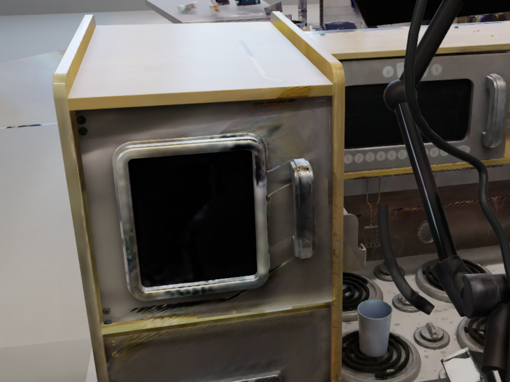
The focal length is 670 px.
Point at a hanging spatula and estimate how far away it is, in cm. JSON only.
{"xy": [366, 244], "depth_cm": 113.0}
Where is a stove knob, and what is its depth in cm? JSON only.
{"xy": [426, 334], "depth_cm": 98.9}
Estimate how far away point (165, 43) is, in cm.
86.3
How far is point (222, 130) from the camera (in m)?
0.673
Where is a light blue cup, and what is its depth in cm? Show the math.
Pixel: (377, 343)
Opposite edges: (375, 299), (375, 357)
Apparent span = 357 - 299 = 58 px
Actual span ≈ 7.8 cm
Distance = focal length · actual span / apparent span = 670 · 7.8 / 58 = 90.1 cm
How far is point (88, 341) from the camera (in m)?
1.916
